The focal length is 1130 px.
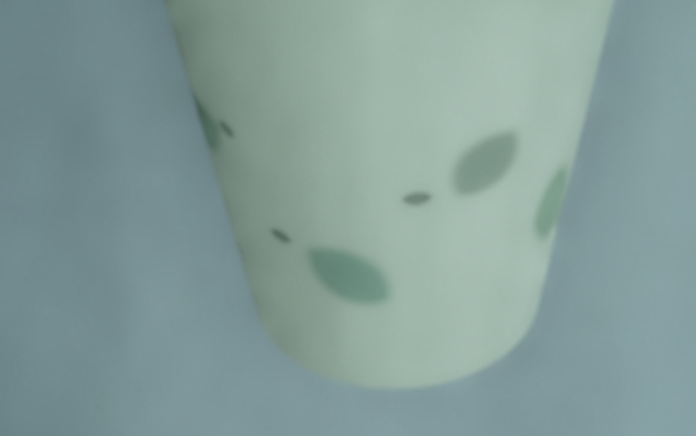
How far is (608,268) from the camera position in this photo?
9.30 inches

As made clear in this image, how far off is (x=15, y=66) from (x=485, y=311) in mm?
99

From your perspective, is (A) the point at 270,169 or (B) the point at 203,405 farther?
(B) the point at 203,405

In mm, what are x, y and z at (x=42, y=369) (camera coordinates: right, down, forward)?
(-66, 33, 245)

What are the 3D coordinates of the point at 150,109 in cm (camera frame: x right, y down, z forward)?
(-3.7, -2.0, 21.5)

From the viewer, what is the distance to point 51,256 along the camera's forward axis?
0.23 metres

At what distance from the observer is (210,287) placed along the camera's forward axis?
235mm

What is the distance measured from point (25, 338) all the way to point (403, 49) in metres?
0.14

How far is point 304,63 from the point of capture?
142 mm

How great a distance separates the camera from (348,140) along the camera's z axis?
0.488 feet

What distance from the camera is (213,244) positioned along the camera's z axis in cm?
23.0

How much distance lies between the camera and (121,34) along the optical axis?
0.681 ft

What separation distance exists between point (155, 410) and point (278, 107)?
12.2 cm

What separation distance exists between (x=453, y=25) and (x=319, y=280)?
0.05 meters

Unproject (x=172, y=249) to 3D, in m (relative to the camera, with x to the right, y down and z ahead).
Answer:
(-0.036, 0.006, 0.230)

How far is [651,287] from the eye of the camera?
0.784 ft

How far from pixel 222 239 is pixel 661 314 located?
9.5 centimetres

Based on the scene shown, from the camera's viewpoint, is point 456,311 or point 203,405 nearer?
point 456,311

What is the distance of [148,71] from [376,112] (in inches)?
3.12

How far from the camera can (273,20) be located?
0.14m
